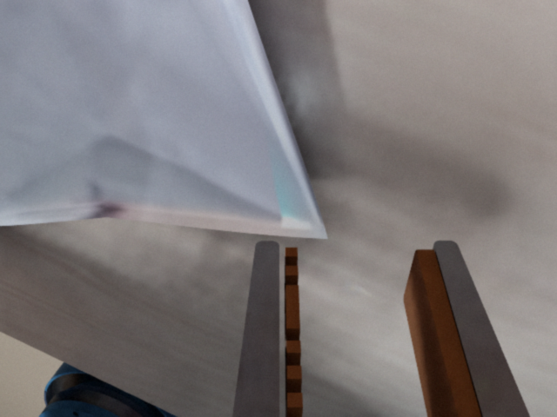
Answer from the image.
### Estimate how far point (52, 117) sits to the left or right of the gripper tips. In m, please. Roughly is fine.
It comes to 0.12 m to the left.

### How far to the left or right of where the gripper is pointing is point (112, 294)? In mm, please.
Roughly 108 mm to the left for point (112, 294).

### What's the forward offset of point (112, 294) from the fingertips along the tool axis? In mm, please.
Roughly 130 mm ahead of the tips.

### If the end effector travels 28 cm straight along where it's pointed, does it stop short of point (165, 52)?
no

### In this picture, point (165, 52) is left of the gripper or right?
Left!

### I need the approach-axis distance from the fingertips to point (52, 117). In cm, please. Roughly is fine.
Around 14 cm to go.

